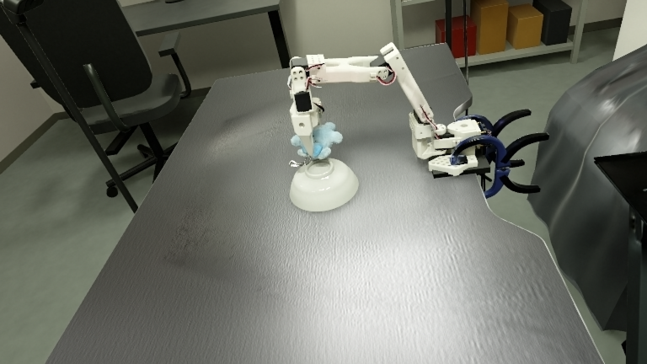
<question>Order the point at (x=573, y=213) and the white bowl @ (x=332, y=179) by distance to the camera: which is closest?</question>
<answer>the white bowl @ (x=332, y=179)</answer>
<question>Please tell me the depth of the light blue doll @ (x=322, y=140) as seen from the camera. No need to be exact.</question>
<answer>0.77 m</answer>
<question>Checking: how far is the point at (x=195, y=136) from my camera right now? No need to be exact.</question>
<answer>1.10 m</answer>
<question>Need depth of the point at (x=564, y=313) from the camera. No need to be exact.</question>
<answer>0.53 m</answer>
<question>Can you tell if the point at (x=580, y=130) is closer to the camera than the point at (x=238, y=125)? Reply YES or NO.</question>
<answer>NO</answer>
